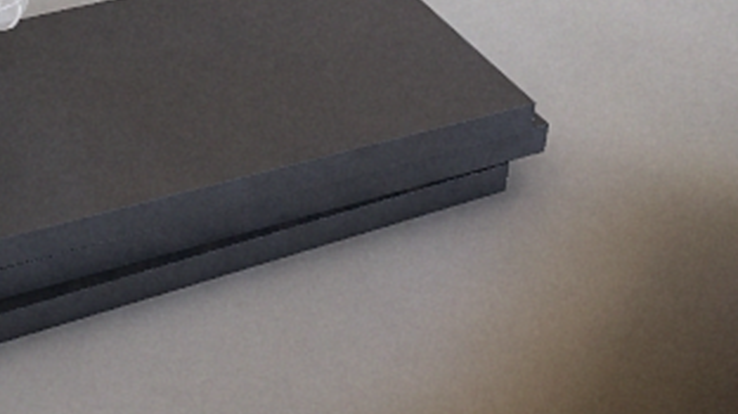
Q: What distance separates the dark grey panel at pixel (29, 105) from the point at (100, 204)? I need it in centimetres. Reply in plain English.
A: They're about 9 cm apart.
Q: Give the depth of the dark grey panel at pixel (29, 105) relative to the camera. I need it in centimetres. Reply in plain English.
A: Roughly 146 cm.
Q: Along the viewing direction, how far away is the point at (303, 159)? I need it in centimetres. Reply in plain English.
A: Its depth is about 145 cm.
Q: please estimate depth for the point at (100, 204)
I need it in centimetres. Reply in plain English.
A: The depth is 140 cm.
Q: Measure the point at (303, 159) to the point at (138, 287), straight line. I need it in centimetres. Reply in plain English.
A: roughly 10 cm
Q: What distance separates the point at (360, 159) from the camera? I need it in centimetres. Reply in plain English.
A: The point at (360, 159) sits about 146 cm away.
